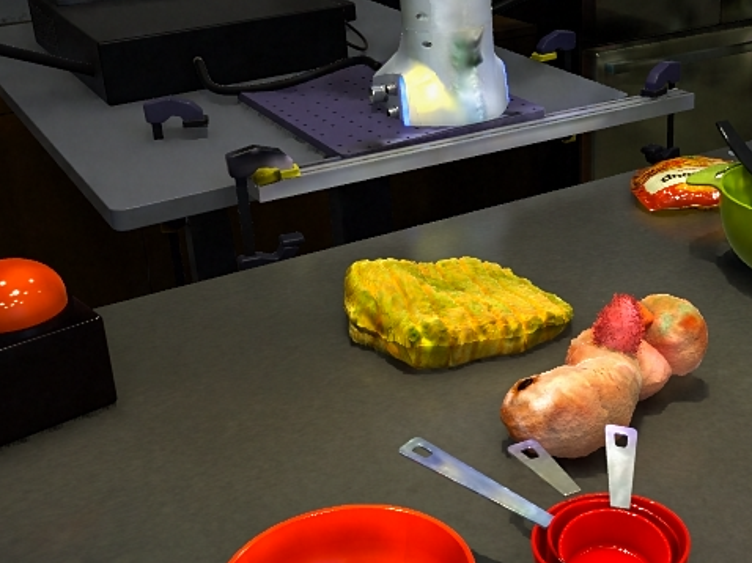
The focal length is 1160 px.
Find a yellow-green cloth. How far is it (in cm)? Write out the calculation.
Location: (378, 298)
Edges: (347, 315), (572, 310)
Size in pixels = √((572 - 347)² + (315 - 310)²) = 225 px
Actual size ≈ 19.1 cm
Distance = focal length · actual size / size in pixels = 1160 · 19.1 / 225 = 98.5 cm
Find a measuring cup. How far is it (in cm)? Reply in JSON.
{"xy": [552, 559], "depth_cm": 64.0}
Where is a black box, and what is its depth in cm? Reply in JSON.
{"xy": [2, 345], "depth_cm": 83.1}
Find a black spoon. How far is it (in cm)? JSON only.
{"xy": [730, 139], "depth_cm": 113.5}
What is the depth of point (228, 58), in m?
1.650
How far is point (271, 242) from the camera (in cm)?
286.5
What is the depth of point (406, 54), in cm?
139.8
